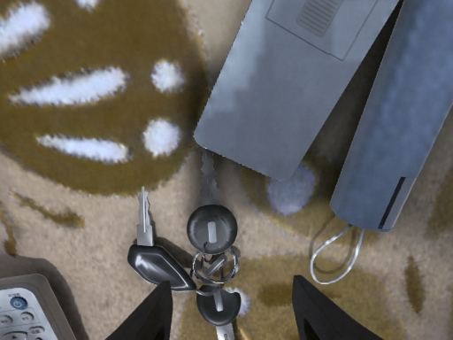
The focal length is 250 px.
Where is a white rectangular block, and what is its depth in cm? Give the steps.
Pixel: (248, 113)
Edges: (236, 34), (339, 97)
Size in the image = sqrt((339 - 236)**2 + (97 - 34)**2) = 121 px
True size ~ 4.9 cm
Distance from the camera = focal length * true size / size in the image = 250 * 4.9 / 121 = 10.1 cm
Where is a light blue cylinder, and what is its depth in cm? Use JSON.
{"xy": [384, 184], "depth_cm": 11.1}
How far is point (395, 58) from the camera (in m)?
0.103
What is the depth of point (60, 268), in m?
0.148
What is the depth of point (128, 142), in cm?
13.0
